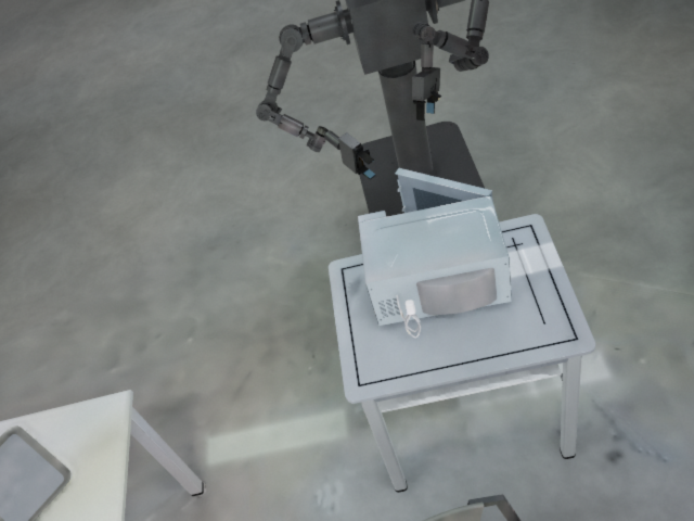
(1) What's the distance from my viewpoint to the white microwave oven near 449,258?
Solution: 2.19 metres
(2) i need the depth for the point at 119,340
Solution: 3.64 metres
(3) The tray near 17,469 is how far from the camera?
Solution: 2.36 metres
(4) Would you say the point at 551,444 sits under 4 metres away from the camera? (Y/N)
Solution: Y
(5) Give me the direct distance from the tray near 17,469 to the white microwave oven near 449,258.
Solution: 1.61 metres
